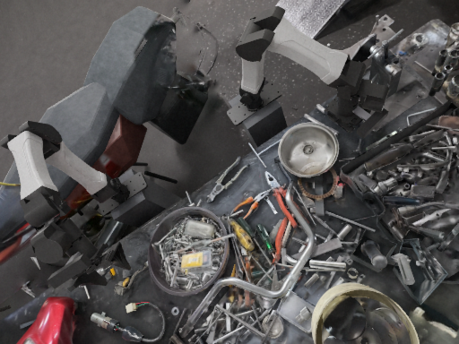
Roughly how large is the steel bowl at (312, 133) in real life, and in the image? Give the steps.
Actual span ≈ 17.8 cm
Edge pixels: (277, 150), (339, 150)
Span in the image = 339 - 277 = 62 px
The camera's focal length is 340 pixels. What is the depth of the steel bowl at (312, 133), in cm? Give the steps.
Distance from the camera = focal length * actual span / span in the image = 340 * 17.8 / 62 = 97.6 cm
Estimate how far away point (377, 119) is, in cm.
89.5
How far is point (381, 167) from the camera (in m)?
0.968
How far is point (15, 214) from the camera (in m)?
1.362
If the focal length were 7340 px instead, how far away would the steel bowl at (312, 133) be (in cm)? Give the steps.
Distance from the camera = focal length * actual span / span in the image = 7340 * 17.8 / 62 = 2107.3 cm
